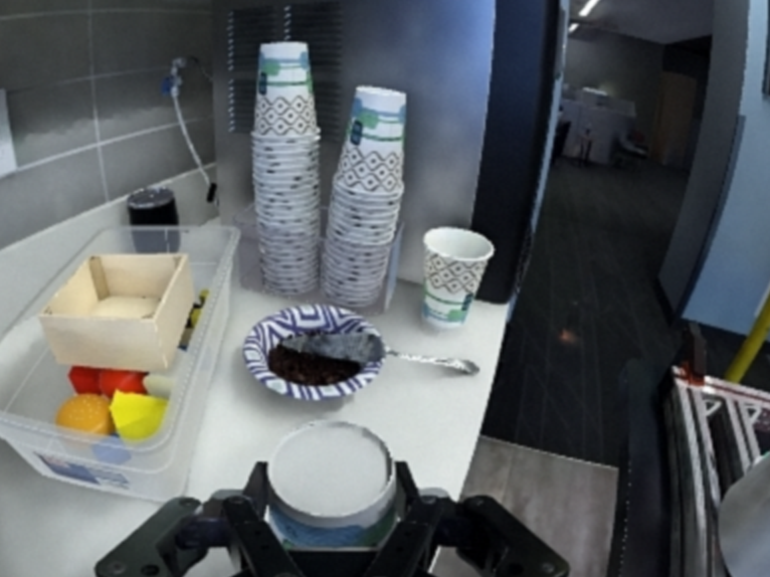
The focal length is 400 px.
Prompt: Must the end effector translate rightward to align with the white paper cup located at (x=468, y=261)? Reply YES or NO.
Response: YES

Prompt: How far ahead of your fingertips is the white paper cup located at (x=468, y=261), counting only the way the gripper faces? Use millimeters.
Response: The white paper cup located at (x=468, y=261) is 246 millimeters ahead.

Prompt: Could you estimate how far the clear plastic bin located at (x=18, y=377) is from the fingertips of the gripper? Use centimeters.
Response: I estimate 30.9 centimeters.

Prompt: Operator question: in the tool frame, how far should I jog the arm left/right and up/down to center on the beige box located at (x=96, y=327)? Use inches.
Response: To line the gripper up with the beige box located at (x=96, y=327) in its own frame, it should move 8.6 inches left and 2.0 inches up.

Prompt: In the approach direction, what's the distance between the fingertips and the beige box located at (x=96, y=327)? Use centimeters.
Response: 13.7 centimeters forward.

